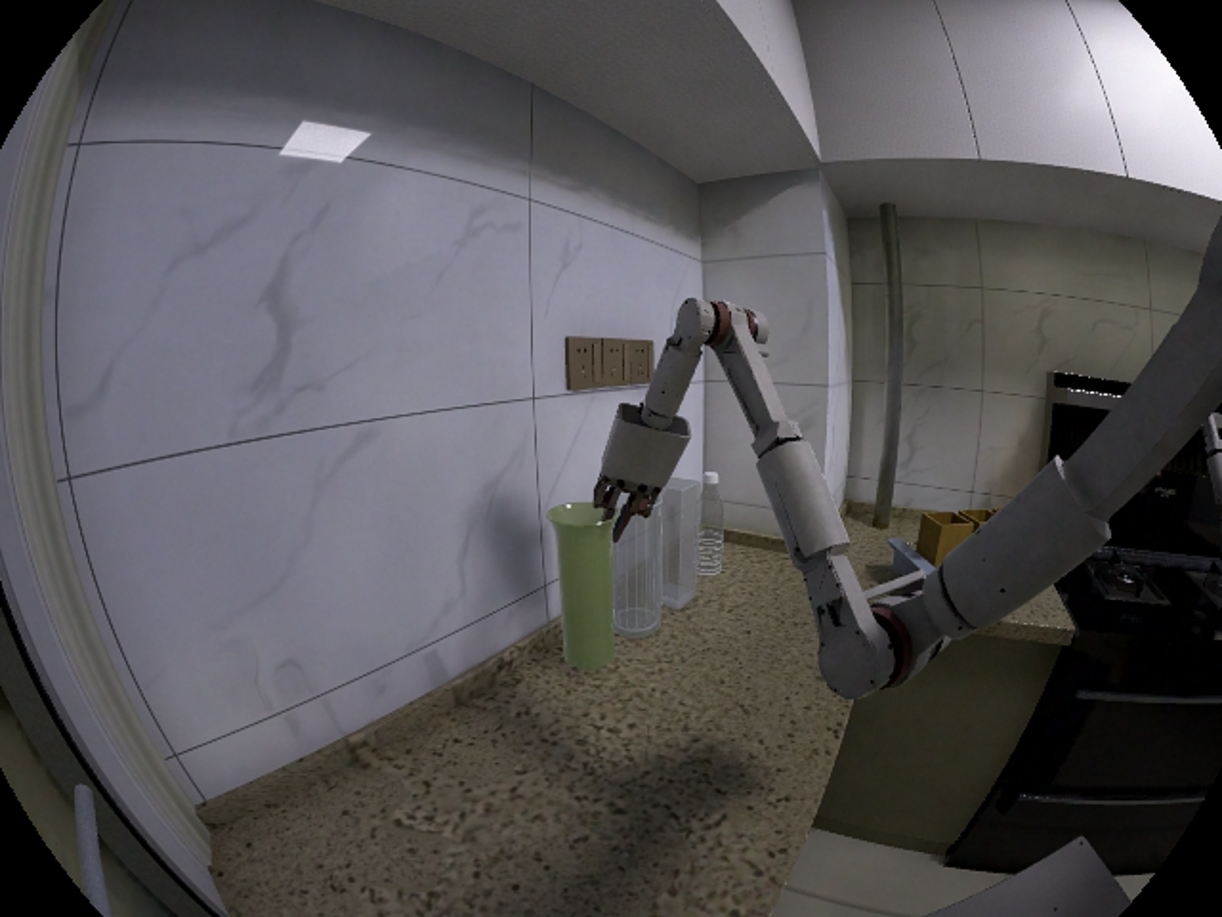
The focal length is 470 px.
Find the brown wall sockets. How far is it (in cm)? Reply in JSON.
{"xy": [617, 354], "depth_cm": 82.8}
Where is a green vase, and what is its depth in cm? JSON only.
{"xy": [585, 625], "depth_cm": 63.1}
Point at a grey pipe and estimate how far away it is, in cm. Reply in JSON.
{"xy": [888, 469], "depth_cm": 115.8}
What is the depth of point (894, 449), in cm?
114.4
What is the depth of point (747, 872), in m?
0.318
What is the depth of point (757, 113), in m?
0.664
